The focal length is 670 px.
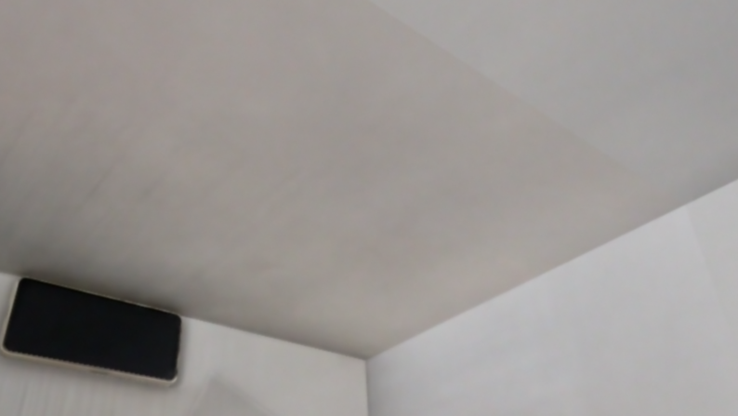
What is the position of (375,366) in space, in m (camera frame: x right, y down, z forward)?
(0.008, 0.205, 0.857)

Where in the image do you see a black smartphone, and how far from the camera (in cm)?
(65, 334), 63.0 cm

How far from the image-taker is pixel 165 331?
2.284 feet

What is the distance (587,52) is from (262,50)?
0.693ft

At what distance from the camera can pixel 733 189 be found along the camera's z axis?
570 mm

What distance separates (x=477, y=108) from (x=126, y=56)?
236mm

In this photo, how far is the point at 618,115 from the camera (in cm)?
49.2

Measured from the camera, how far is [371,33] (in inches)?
16.36

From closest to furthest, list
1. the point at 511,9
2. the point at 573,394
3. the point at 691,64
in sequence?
the point at 511,9, the point at 691,64, the point at 573,394

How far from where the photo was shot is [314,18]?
1.323ft

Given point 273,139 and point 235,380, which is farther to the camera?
point 235,380

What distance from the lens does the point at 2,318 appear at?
61.3cm

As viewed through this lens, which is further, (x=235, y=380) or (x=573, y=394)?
(x=235, y=380)

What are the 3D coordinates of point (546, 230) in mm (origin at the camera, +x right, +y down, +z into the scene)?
(167, 21, 624)

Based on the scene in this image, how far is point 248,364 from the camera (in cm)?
75.8

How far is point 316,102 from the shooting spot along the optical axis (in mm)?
464

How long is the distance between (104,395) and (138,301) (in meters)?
0.102

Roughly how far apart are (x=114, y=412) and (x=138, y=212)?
21.2 centimetres
